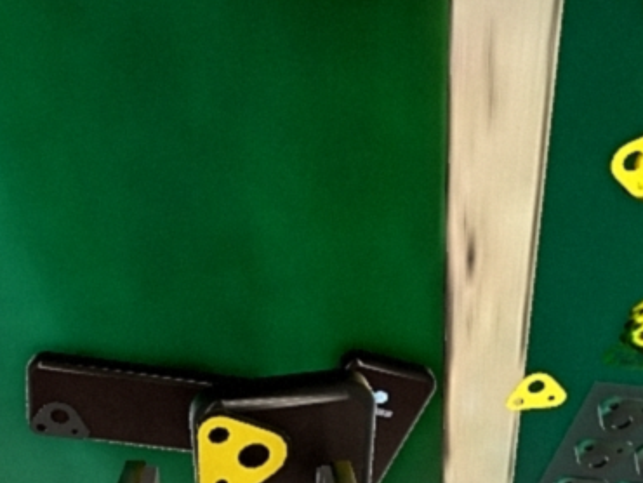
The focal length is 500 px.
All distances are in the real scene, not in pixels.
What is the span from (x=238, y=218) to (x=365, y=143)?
0.192ft

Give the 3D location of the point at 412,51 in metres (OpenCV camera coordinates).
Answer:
(0.030, -0.068, 0.184)

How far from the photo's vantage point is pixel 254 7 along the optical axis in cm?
16.9

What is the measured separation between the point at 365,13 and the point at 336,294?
0.377 ft

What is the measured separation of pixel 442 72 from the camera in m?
0.19

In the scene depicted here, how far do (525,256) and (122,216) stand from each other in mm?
169

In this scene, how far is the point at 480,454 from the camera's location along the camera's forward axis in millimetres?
278

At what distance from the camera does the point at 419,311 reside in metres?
0.24

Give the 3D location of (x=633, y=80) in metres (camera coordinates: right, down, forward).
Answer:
(0.109, -0.058, 0.199)

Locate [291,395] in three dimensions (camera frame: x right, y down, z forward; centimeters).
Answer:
(-0.9, 3.7, 12.3)

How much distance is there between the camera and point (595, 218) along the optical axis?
8.78 inches

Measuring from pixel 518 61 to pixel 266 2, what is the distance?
0.300 ft

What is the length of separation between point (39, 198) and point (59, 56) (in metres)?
0.06

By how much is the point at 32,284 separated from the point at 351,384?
0.512ft

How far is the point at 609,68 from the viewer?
7.69 inches

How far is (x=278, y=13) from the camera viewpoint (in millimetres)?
171

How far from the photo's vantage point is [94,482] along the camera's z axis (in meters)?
0.26

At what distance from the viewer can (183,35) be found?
170mm
